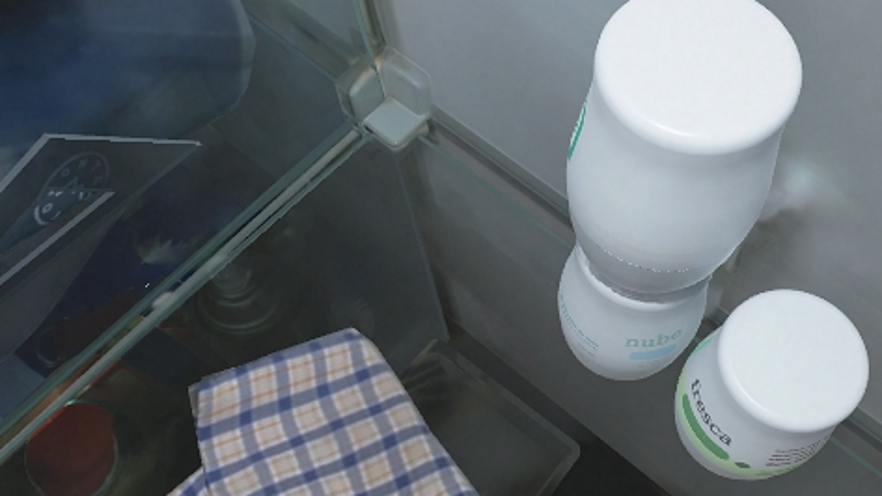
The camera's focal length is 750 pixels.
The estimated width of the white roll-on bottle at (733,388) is 68 millimeters.
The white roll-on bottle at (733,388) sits 225 millimeters from the camera.
